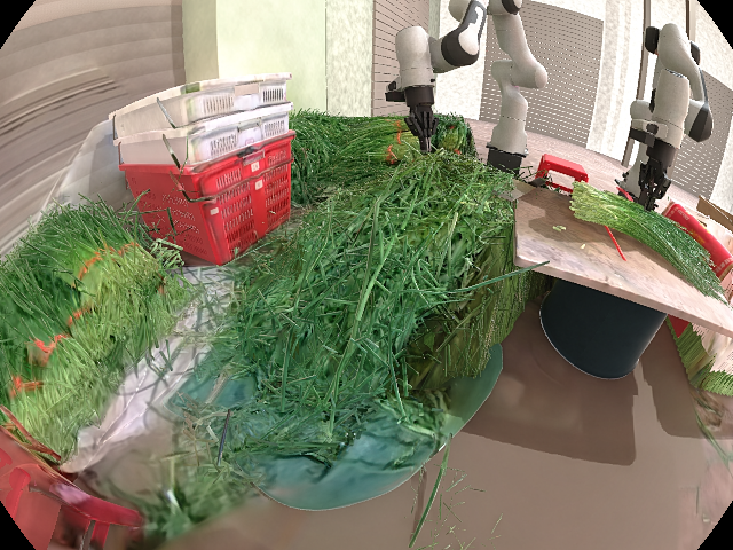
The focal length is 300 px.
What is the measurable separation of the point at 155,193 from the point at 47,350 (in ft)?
2.186

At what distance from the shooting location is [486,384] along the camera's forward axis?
54.3 cm

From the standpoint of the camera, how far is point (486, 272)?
1.781 feet

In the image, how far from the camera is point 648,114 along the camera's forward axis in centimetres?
61.6

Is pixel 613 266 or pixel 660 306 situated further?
pixel 613 266

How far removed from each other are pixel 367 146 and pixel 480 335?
99.3 cm

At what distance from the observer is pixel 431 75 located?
614 mm

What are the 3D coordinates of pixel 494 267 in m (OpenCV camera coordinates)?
(0.247, -0.014, 0.536)

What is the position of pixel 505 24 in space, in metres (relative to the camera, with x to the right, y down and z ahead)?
(0.487, -0.877, 0.694)

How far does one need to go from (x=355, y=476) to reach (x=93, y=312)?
2.190 ft

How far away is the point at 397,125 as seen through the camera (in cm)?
123.1

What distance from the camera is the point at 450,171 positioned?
634 millimetres

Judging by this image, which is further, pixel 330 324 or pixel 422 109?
pixel 422 109

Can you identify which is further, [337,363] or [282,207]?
[282,207]

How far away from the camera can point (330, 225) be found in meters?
0.642

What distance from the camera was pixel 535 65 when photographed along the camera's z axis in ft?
2.503

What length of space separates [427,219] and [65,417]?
35.76 inches

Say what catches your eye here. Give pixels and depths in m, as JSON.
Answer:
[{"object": "white crate", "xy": [202, 134], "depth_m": 0.632}]
